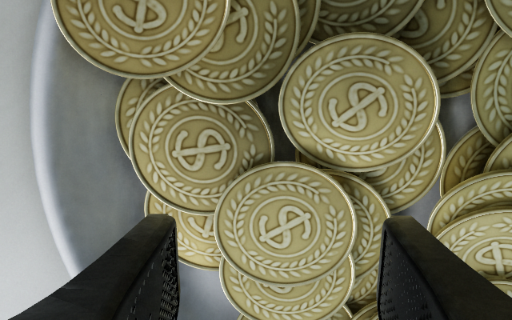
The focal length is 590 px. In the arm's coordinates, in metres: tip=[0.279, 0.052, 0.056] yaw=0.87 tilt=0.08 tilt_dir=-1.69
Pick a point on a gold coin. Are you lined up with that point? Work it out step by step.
Gold coin: pixel (310, 219)
Going straight down, the gripper lands at: (283, 211)
Offset right in the picture ≈ 0.006 m
Offset up in the picture ≈ -0.002 m
Picture right, in the arm's axes = (cos(yaw), sin(yaw)) = (cos(0.87), sin(0.87)) = (0.645, 0.764)
Picture up, in the arm's axes = (-sin(yaw), cos(yaw)) = (-0.764, 0.645)
Move = offset right × picture right + offset up × picture up = 0.006 × (0.645, 0.764) + (-0.002) × (-0.764, 0.645) = (0.005, 0.003) m
Target = tip + move = (0.279, 0.052) + (0.005, 0.003) = (0.284, 0.055) m
Length of the move = √(0.005² + 0.003²) = 0.006 m
Lined up (within 0.02 m)? 0.006 < 0.02, so yes
